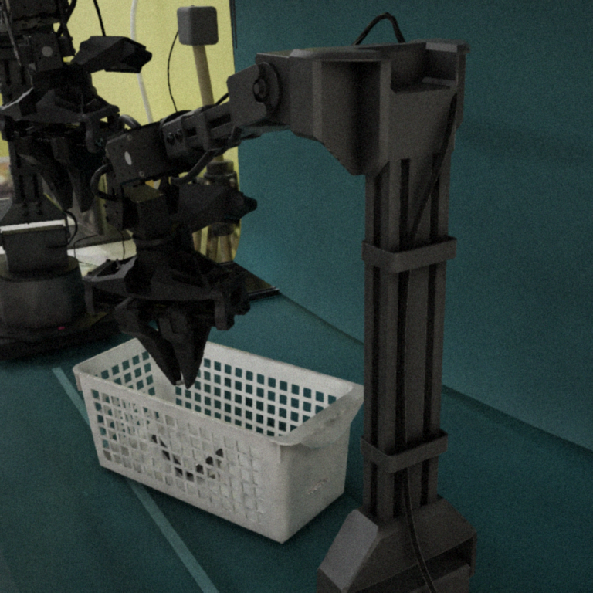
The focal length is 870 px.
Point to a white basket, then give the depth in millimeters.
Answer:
(274, 506), 819 millimeters

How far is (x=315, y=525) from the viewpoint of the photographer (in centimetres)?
86.8

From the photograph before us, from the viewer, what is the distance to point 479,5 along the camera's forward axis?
37.57 inches

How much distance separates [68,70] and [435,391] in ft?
1.95

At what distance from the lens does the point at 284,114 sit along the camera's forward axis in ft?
1.46

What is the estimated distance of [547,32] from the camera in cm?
87.5

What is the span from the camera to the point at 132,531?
2.846 feet

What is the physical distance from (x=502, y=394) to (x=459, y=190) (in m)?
0.25

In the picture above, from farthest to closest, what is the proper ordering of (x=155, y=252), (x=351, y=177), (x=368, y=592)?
(x=351, y=177) → (x=155, y=252) → (x=368, y=592)

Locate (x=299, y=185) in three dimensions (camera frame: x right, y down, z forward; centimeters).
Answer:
(0.4, -17.8, 140.0)

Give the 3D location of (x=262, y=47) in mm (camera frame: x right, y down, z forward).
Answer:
(-56, -406, 1422)

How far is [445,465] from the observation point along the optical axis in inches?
38.22

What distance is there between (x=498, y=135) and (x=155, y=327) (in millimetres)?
644

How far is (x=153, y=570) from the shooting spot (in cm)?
81.0

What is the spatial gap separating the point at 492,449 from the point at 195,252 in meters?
0.44

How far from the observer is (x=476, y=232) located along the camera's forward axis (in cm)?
103.3

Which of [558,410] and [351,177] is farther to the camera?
[351,177]

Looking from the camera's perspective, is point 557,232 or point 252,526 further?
point 557,232
